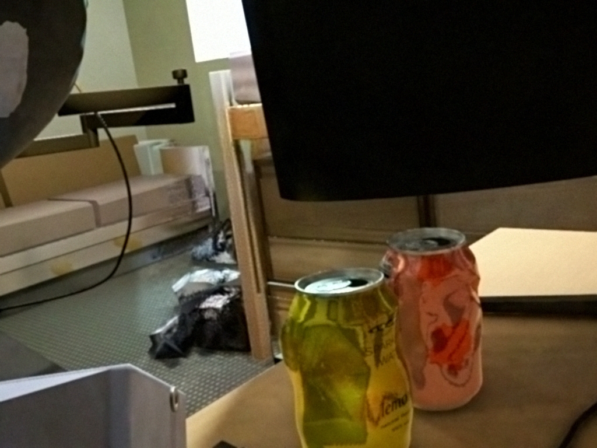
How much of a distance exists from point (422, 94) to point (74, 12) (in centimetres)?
44.8

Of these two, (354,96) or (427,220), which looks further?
(427,220)

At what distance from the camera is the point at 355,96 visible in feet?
1.950

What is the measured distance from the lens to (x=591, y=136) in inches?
22.14

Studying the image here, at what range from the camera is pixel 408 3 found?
54.6 cm

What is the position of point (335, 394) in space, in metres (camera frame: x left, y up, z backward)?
(-0.022, -0.100, -0.378)

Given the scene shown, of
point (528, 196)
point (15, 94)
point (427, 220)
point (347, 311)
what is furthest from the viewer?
point (427, 220)

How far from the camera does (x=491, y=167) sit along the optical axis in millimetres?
585

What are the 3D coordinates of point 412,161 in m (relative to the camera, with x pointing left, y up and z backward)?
(-0.106, 0.058, -0.601)

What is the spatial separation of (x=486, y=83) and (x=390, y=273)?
21.7 centimetres

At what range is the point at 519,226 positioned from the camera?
1703mm

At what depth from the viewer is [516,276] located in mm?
709

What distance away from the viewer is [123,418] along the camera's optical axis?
4.11 inches

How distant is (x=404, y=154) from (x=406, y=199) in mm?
1328

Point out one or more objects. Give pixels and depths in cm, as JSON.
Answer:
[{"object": "yellow can", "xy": [334, 329], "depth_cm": 36.4}, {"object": "black keyboard cable", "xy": [568, 436], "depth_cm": 39.7}]

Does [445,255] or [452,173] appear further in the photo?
[452,173]

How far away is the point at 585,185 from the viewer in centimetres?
156.8

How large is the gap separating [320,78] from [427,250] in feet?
0.764
